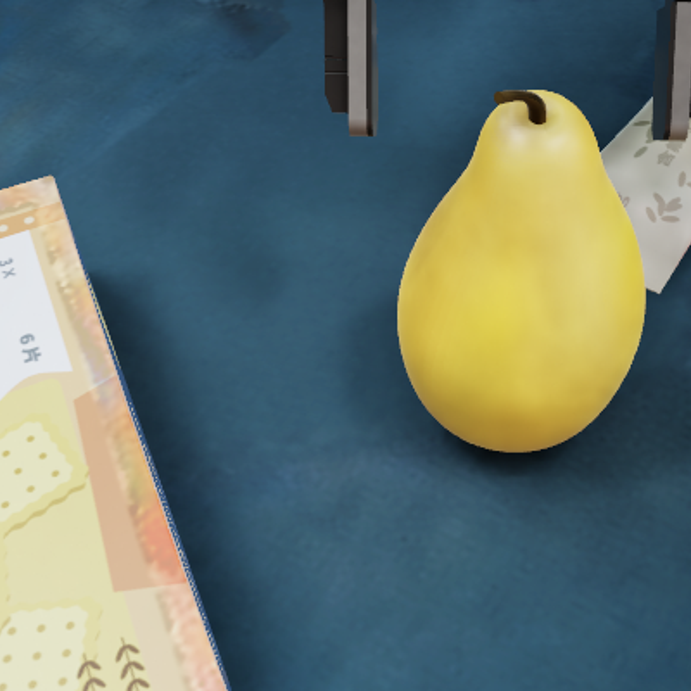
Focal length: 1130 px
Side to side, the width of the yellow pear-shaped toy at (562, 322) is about 6.9 cm.
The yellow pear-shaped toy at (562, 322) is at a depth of 30.2 cm.
